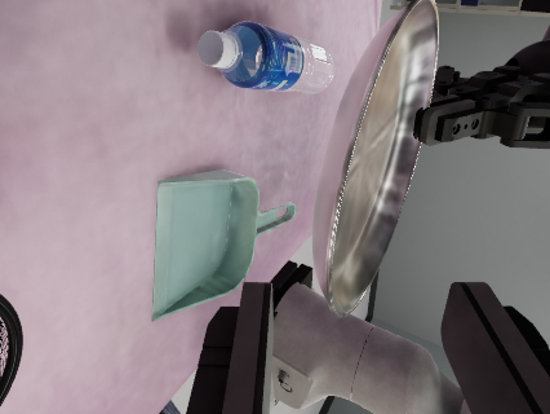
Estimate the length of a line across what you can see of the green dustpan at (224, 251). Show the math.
Real size ≈ 14.3 cm
Edge pixels: (222, 296), (228, 170)
Size in pixels = √((228 − 222)² + (296 − 170)²) = 126 px
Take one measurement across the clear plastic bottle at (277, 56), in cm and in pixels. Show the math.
Real size ≈ 6.0 cm
Edge pixels: (271, 91), (282, 31)
Size in pixels = √((282 − 271)² + (91 − 31)²) = 61 px
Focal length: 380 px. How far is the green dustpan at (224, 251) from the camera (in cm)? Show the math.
Depth = focal length × real size / size in pixels = 380 × 14.3 / 126 = 43.1 cm
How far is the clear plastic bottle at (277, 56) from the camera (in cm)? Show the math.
Depth = focal length × real size / size in pixels = 380 × 6.0 / 61 = 37.4 cm
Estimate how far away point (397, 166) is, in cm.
23.0
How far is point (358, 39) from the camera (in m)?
0.695
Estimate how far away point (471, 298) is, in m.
0.085
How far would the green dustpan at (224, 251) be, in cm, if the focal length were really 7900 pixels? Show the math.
Depth = focal length × real size / size in pixels = 7900 × 14.3 / 126 = 896.6 cm
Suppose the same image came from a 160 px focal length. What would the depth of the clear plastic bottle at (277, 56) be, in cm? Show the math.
Depth = focal length × real size / size in pixels = 160 × 6.0 / 61 = 15.7 cm
